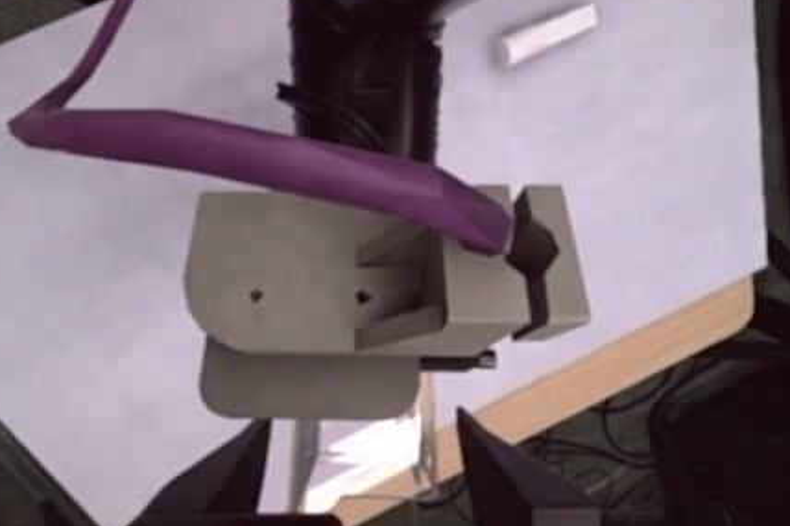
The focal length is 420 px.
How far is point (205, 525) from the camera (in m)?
0.114
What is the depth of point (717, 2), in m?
0.393
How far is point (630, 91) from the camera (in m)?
0.401
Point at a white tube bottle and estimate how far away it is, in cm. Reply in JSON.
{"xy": [512, 47], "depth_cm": 34.2}
